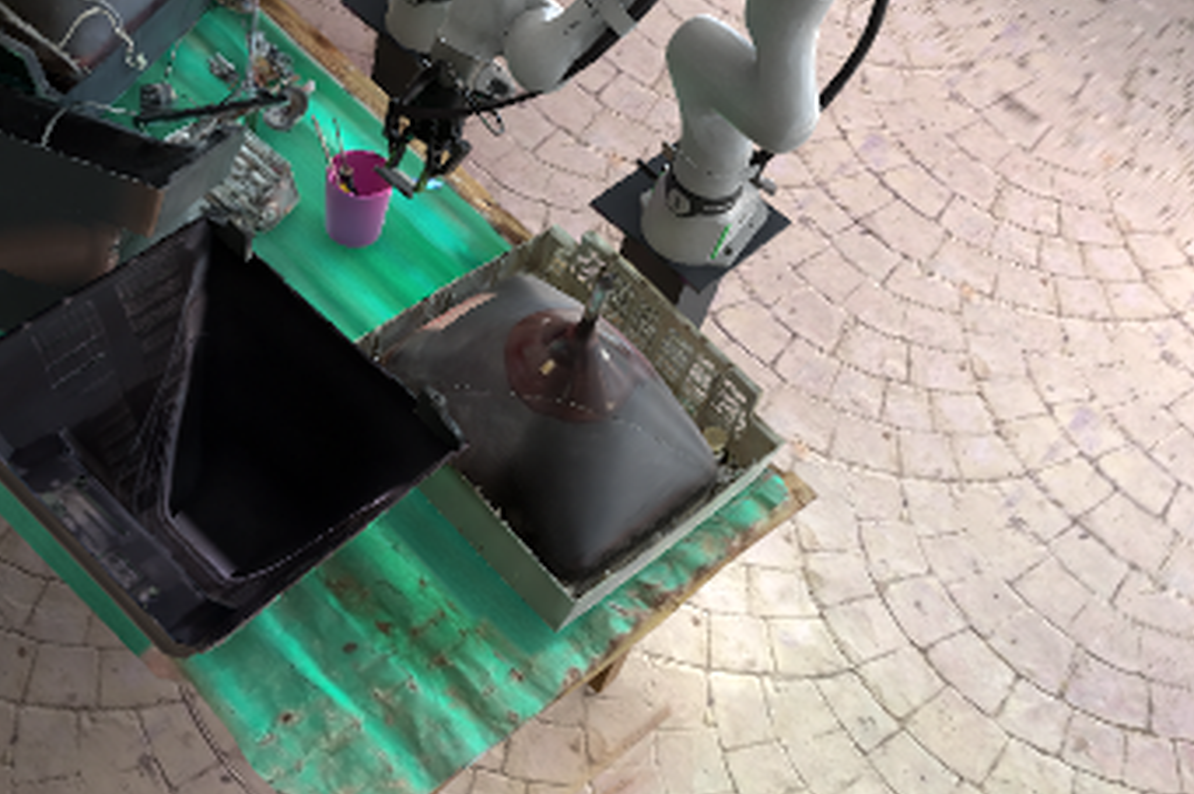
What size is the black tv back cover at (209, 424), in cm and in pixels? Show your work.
Actual size ≈ 46.8 cm
Edges: (93, 279), (321, 564)
Size in pixels = sqrt((321 - 93)^2 + (564 - 279)^2) = 365 px
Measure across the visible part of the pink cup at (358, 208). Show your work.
Actual size ≈ 15.3 cm
Edges: (358, 150), (358, 247)
Size in pixels = 247 - 150 = 97 px
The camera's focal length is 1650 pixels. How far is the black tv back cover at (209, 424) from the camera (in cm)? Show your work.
Distance from the camera = focal length * actual size / size in pixels = 1650 * 46.8 / 365 = 211.6 cm
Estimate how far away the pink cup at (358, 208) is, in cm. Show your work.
Distance from the camera = focal length * actual size / size in pixels = 1650 * 15.3 / 97 = 260.3 cm
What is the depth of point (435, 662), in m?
2.212
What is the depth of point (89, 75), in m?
2.620
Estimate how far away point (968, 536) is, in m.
3.360
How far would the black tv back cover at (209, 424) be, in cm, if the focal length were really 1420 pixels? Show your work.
Distance from the camera = focal length * actual size / size in pixels = 1420 * 46.8 / 365 = 182.1 cm
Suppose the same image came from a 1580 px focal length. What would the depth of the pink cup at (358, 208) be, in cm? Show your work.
Distance from the camera = focal length * actual size / size in pixels = 1580 * 15.3 / 97 = 249.2 cm
